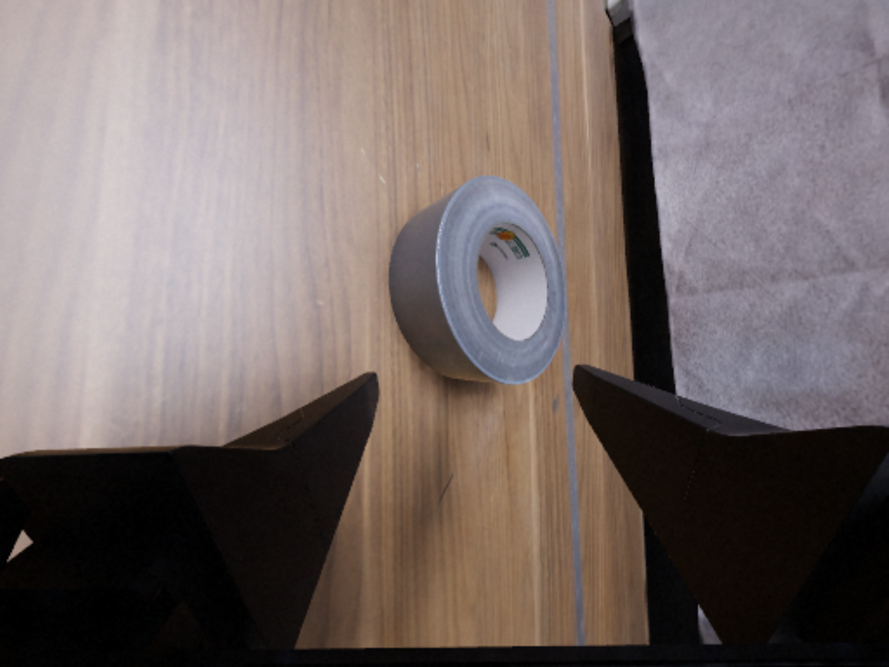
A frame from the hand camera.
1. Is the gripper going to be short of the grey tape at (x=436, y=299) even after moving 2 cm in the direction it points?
Yes
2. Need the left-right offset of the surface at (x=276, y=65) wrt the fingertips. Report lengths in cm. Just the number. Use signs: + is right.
-10
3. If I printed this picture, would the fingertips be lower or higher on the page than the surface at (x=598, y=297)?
Lower
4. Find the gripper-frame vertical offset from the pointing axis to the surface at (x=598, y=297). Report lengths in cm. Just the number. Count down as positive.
3
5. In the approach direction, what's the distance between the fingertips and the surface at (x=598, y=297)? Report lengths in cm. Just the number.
30
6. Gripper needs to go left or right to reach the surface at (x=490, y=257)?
right
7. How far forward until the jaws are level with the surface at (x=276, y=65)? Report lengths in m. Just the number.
0.09
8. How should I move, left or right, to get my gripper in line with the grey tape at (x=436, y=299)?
left
